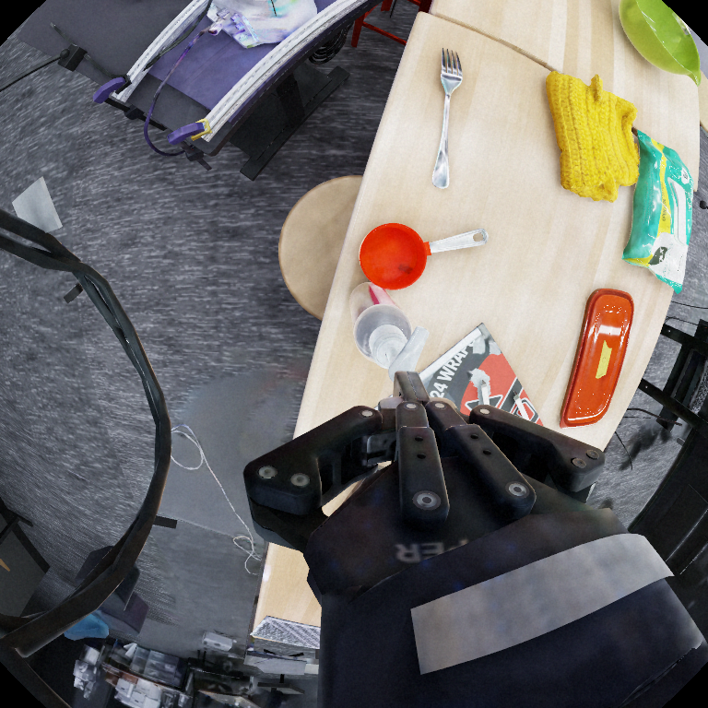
### Looking at this photo, is the pump bottle near x=393, y=347 farther from the camera than the silver fork near x=440, y=171?
no

### Of the point at x=475, y=167 and the red food container near x=612, y=304, which sits deeper in the scene?
the red food container near x=612, y=304

### Estimate the distance between the camera and the red measuring cup near x=390, y=243.
roughly 35.7 centimeters

